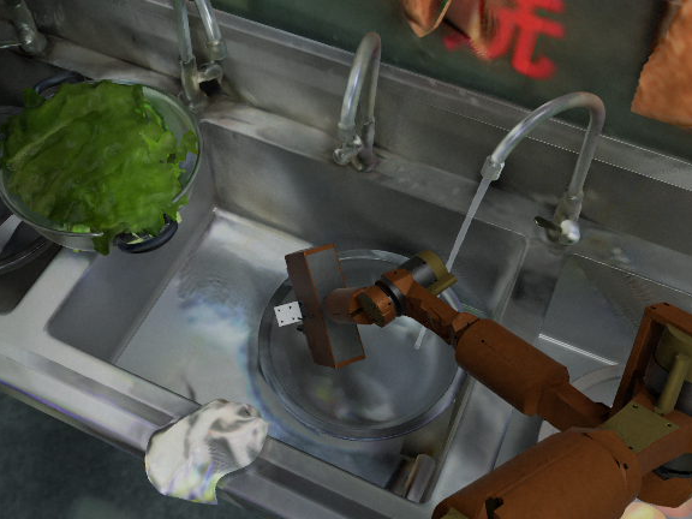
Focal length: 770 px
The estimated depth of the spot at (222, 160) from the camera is 122.6 centimetres.
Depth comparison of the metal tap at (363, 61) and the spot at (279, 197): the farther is the spot at (279, 197).
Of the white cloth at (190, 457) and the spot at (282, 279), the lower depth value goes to the white cloth at (190, 457).
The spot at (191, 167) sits 108.8 centimetres from the camera.
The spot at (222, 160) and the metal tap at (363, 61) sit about 42.6 centimetres from each other.
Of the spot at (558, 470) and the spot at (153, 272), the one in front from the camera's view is the spot at (558, 470).
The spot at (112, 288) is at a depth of 109.6 centimetres.
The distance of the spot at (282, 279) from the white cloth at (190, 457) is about 48.7 centimetres.
